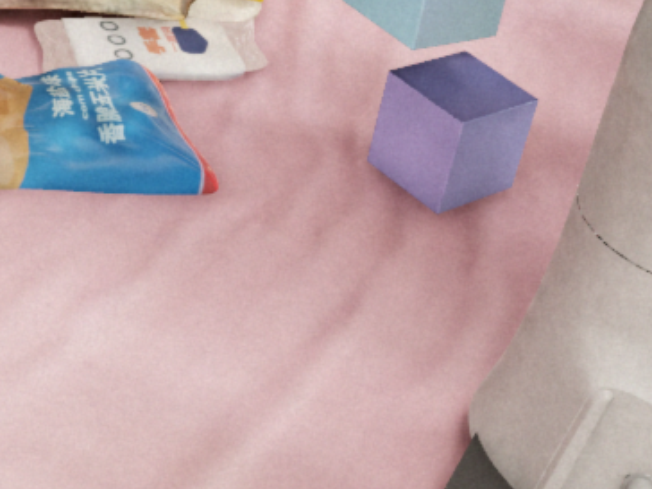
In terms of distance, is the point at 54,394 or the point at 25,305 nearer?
the point at 54,394

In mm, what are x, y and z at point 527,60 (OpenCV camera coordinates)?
(153, -140, 1139)

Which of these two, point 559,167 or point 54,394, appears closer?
point 54,394

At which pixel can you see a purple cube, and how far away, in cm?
[428,108], 91.5 cm

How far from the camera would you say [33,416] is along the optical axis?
0.723 metres

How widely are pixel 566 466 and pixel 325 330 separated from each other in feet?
0.601

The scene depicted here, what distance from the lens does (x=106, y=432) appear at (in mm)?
723

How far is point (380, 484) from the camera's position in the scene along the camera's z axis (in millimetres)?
728

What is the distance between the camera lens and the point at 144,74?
95.8 cm

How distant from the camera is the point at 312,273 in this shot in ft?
2.823

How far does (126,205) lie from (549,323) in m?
0.292

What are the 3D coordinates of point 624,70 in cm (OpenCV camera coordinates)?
(12.7, -7.4, 63.8)

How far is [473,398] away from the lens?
76.9cm

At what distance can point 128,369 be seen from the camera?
30.04 inches

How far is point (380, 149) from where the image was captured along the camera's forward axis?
3.141ft

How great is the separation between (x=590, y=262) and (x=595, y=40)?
1.846 feet

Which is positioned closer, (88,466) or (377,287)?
(88,466)

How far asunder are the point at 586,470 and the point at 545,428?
0.027 m
